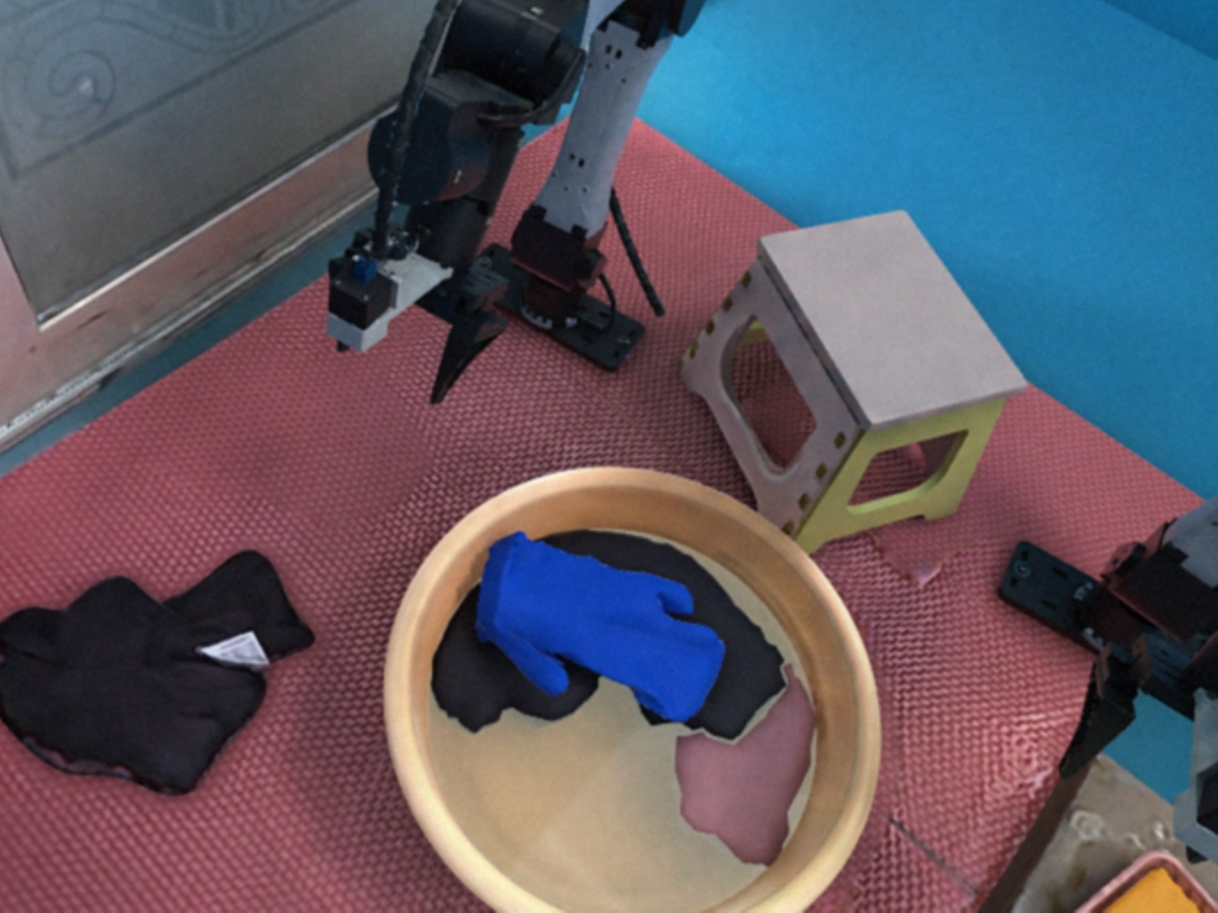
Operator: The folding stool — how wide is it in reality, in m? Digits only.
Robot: 0.255
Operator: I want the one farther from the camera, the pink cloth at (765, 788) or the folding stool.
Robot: folding stool
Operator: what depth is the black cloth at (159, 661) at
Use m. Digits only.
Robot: 0.871
